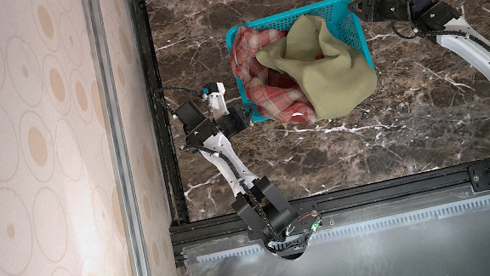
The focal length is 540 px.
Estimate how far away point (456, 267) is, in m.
1.404
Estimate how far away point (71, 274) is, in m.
0.782
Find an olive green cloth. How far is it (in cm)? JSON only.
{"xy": [334, 80], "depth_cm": 136.2}
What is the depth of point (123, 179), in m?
1.106
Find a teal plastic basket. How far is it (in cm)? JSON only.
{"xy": [339, 11], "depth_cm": 147.3}
